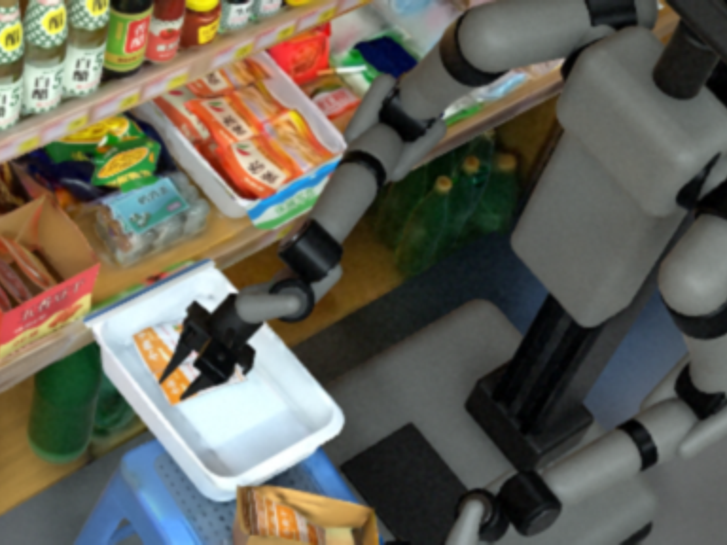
Q: Estimate the distance that separates the spot at pixel (608, 27) and the white plastic tray located at (252, 443). In metres, please. Roughly is fine.
A: 0.8
Q: Estimate depth: the clear egg pack located at (144, 220). In metres, please. Roughly is fine.
A: 2.5
Q: Compute the norm of the vector from the spot at pixel (379, 462) to the clear egg pack located at (144, 220). In metres, please. Roughly is fine.
A: 0.6
